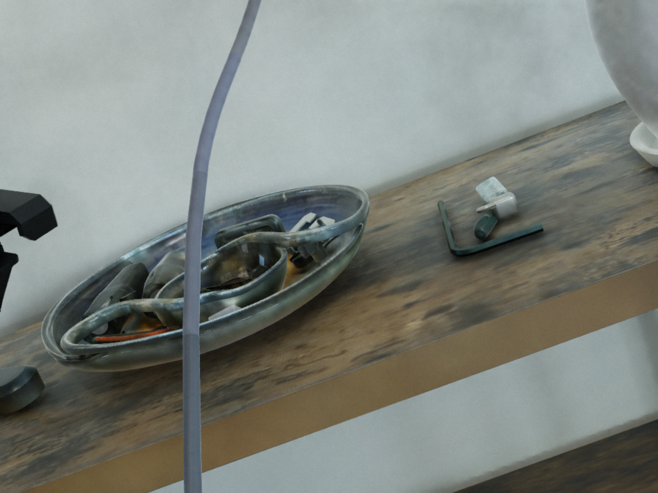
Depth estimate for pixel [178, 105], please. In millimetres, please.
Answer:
roughly 796 millimetres
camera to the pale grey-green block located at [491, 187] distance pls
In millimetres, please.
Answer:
roughly 658 millimetres
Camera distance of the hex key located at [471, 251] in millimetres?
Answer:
roughly 590 millimetres
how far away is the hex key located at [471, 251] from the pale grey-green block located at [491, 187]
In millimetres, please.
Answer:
roughly 89 millimetres
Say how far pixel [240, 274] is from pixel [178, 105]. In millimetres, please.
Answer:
roughly 227 millimetres
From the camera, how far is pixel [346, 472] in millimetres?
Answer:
roughly 928 millimetres
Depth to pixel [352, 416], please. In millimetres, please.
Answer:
roughly 506 millimetres
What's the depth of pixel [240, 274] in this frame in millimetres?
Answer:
roughly 652 millimetres
